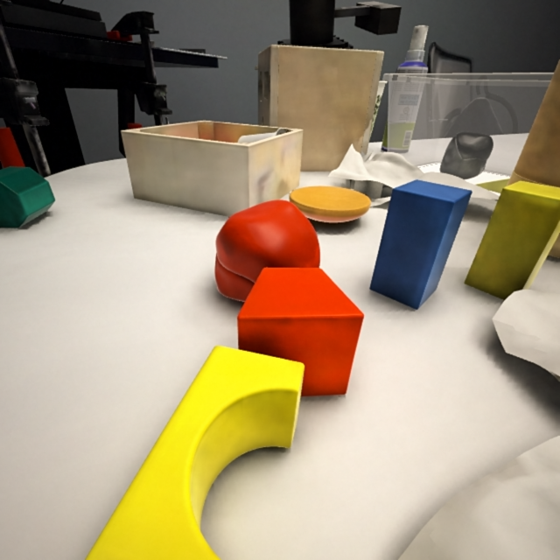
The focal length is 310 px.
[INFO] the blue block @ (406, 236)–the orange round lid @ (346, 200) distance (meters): 0.119
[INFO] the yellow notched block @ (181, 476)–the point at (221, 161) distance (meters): 0.239
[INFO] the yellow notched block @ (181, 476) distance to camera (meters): 0.066
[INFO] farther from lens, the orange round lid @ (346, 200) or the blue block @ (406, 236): orange round lid
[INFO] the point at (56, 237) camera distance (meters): 0.236
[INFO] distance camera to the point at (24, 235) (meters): 0.237
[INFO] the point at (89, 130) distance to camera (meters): 1.263
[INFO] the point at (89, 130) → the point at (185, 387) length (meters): 1.497
